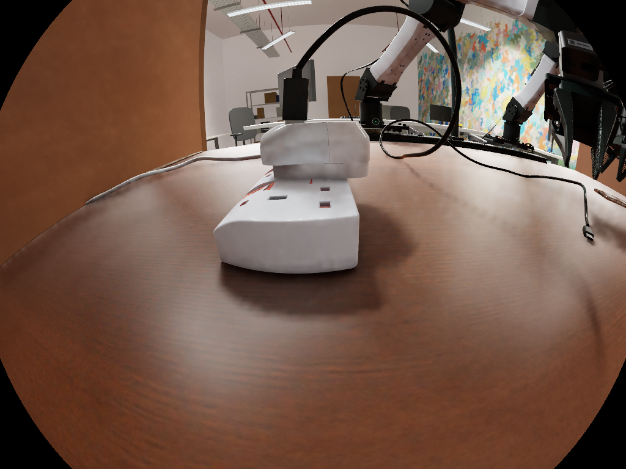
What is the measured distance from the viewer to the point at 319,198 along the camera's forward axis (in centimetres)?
10.4

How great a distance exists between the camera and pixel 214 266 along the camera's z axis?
4.08 inches

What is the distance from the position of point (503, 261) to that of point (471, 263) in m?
0.022

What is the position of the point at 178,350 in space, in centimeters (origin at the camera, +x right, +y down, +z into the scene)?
(-4.4, 3.8, 6.1)

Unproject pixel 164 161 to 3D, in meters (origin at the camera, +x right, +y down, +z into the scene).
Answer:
(-0.371, -0.182, 0.476)

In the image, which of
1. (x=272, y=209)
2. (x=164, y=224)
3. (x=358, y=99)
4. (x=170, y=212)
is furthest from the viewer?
(x=358, y=99)

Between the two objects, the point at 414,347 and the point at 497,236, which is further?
the point at 497,236

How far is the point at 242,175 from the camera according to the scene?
0.269 m

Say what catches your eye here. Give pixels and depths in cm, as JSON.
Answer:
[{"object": "white power strip", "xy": [284, 209], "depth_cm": 9.4}, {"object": "white charger plug adapter", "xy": [279, 143], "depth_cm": 12.4}, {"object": "black usb charging cable", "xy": [330, 31], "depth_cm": 9.5}]

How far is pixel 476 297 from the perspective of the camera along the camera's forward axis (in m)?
0.074

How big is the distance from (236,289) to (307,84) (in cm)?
11.8

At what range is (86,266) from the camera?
10.3 centimetres

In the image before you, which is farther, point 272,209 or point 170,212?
point 170,212

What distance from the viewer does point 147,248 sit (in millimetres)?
121

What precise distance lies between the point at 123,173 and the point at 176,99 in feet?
0.868

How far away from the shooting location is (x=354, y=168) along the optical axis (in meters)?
0.128

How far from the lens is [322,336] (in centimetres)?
6.8

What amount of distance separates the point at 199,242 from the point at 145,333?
2.70 inches
